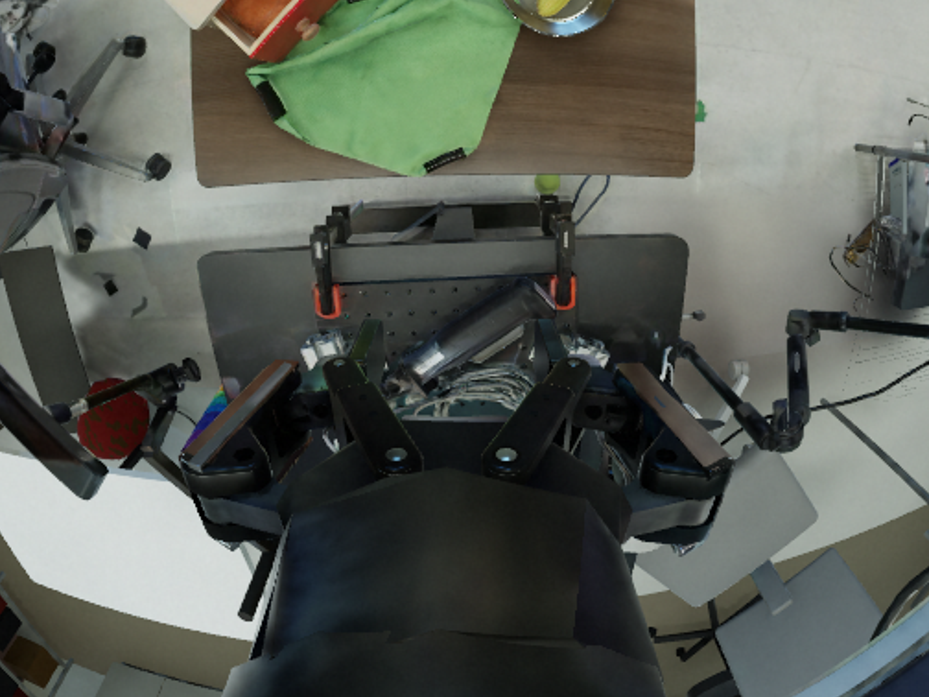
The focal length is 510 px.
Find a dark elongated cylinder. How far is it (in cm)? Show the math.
Location: (496, 312)
Edges: (451, 320), (477, 363)
Apparent size = sqrt((477 - 451)^2 + (363 - 320)^2) = 50 px
Actual size: about 5.5 cm
Distance = focal length * actual size / apparent size = 510 * 5.5 / 50 = 56.1 cm
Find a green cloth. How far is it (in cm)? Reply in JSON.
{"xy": [404, 78], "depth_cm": 54.6}
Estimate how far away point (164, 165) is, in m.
1.19
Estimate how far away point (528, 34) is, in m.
0.53
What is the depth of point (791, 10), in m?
1.12
